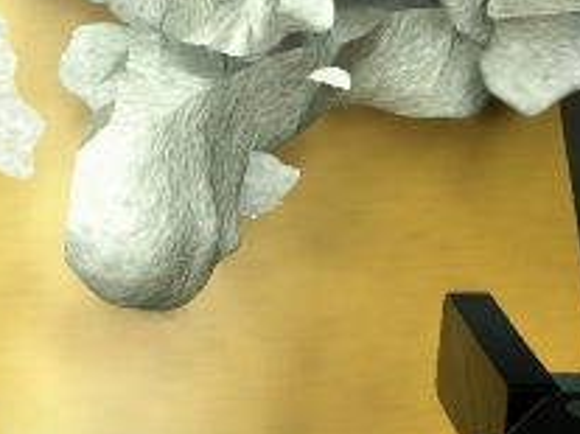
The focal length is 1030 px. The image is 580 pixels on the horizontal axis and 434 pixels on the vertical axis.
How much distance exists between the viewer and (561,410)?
0.145m

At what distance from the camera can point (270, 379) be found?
0.325 meters

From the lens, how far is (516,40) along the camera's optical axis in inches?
11.78

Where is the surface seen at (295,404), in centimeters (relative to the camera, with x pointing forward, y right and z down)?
(32.5, 0.1, 5.8)

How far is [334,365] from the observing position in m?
0.330

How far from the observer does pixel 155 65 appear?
23.1 centimetres

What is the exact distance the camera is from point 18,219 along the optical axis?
320mm

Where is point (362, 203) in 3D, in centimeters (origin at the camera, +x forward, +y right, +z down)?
(34.2, 2.3, -0.5)

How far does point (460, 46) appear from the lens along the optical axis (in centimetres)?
30.8

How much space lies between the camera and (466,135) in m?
0.354

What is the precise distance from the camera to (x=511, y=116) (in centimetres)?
35.8
